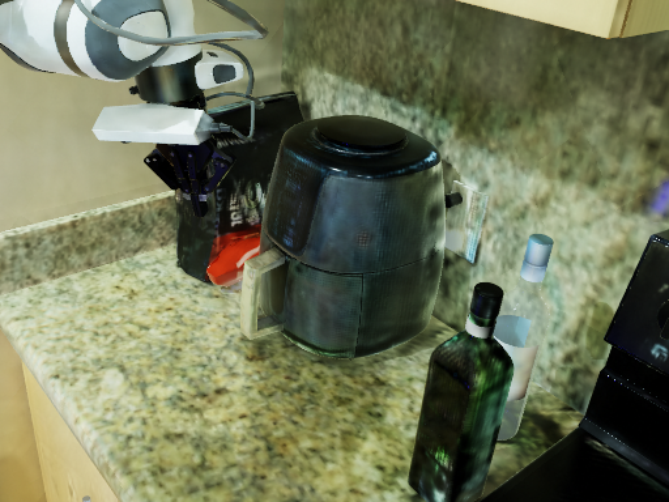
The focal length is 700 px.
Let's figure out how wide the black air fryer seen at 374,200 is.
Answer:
28.9 cm.
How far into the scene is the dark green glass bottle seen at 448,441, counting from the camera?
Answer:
80.8 cm.
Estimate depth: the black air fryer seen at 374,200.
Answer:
97.6 cm.
